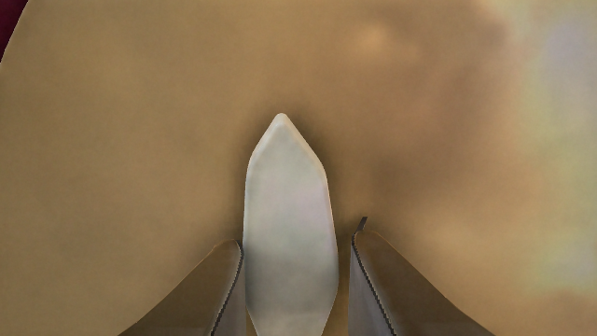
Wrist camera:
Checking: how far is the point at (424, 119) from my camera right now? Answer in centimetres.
About 9.1cm.
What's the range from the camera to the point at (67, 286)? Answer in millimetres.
About 108mm.
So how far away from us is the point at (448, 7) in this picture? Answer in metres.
About 0.082m.
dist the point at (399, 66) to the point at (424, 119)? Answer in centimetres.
About 1.0cm.
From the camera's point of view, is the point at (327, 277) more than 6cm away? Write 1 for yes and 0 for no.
1
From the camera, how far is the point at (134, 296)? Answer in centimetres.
About 10.9cm.
